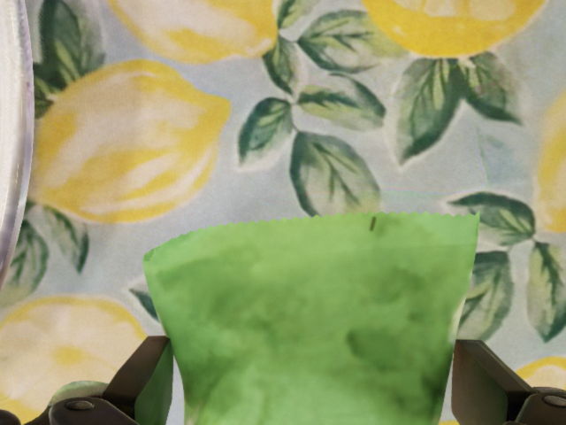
I want the one farther from the camera, the point at (240, 84) or the green sachet located at (236, 320).
Options: the green sachet located at (236, 320) | the point at (240, 84)
the point at (240, 84)
Does the camera see the point at (393, 359) at a greater distance than the point at (109, 255)?
Options: Yes | No
No
Depth to the point at (183, 80), please.
Options: 72.1 centimeters | 40.7 centimeters | 23.0 centimeters
23.0 centimeters
Depth of the point at (389, 18) from the viewer?
Options: 15.0 centimeters | 10.2 centimeters | 22.0 centimeters
22.0 centimeters
